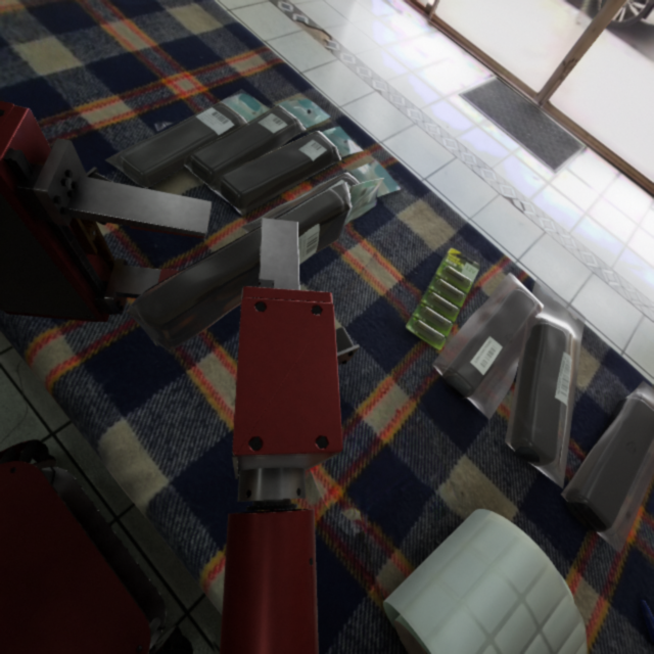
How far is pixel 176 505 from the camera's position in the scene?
0.30 metres

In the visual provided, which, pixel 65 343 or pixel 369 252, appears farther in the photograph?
pixel 369 252

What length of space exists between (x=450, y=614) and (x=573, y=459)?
0.25 m

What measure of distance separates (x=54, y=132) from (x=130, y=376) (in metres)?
0.32

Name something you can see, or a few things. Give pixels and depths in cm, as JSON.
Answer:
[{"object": "green battery card", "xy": [442, 306], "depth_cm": 43.6}, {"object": "bagged remote", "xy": [473, 372], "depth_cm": 38.9}, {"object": "dark grey remote", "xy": [613, 477], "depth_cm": 37.3}, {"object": "packaged remote", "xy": [207, 127], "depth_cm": 45.6}]

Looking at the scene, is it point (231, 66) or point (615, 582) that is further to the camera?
point (231, 66)

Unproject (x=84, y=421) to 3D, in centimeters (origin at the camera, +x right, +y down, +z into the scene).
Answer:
(-20.7, 8.1, 31.1)

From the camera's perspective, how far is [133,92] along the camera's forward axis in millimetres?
484

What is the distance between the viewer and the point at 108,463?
0.992 ft

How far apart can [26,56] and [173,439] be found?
537 millimetres

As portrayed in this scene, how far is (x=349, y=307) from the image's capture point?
1.369 ft

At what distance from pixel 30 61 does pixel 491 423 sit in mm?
720

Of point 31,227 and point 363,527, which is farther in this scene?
point 363,527

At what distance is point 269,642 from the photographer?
0.517 feet

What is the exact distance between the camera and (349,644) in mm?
286

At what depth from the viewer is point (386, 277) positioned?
1.465ft

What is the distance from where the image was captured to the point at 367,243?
1.517ft

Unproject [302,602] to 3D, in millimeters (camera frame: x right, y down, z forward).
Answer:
(-11, 129, 170)
